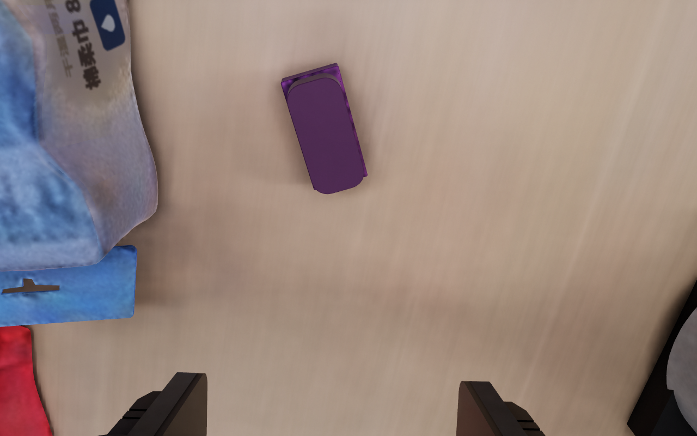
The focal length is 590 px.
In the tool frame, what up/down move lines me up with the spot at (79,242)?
Go 0.026 metres up.

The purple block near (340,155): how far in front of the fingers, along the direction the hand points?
It's 0.164 metres.

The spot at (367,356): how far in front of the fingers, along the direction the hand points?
It's 0.236 metres.

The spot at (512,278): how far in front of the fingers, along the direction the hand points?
It's 0.225 metres.

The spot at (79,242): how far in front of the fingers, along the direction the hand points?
It's 0.129 metres.

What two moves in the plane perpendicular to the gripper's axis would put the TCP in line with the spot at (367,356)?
Shift 0.020 metres right and 0.065 metres down.

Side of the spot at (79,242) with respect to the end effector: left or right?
Left, that's it.

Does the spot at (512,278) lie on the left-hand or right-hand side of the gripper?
right

